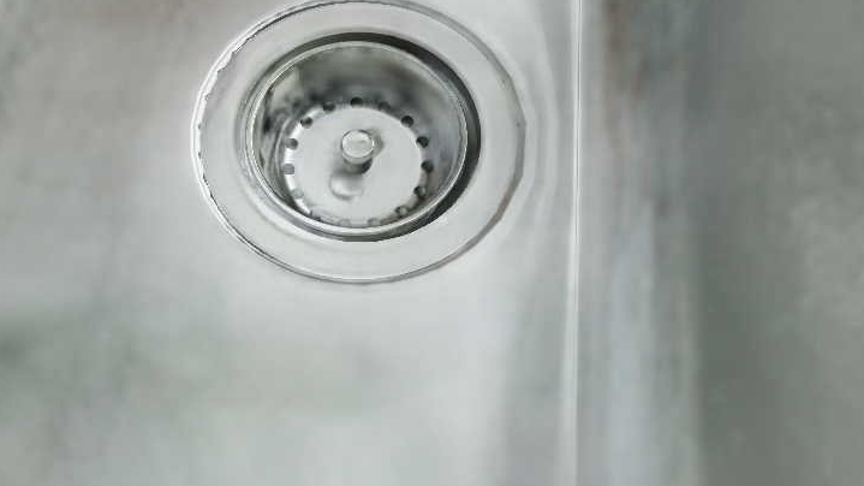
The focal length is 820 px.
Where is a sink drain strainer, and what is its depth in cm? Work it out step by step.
Location: (403, 123)
Endpoints: (259, 90), (452, 186)
Apparent size = √((452 − 259)² + (186 − 90)²) = 216 px
Real size ≈ 7.9 cm
Distance = focal length × real size / apparent size = 820 × 7.9 / 216 = 30.0 cm
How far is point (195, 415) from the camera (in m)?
0.244
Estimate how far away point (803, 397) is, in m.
0.176
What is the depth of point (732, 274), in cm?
22.1
